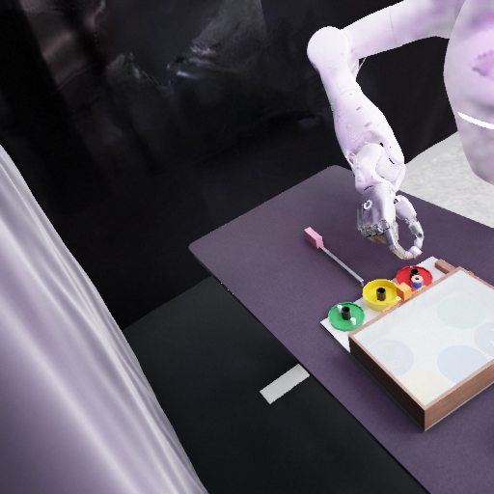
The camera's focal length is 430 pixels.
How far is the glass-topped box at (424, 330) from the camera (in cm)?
72.0
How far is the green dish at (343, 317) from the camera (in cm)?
88.4
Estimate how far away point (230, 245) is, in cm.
122.3
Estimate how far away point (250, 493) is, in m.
1.389
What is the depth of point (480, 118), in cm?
85.8
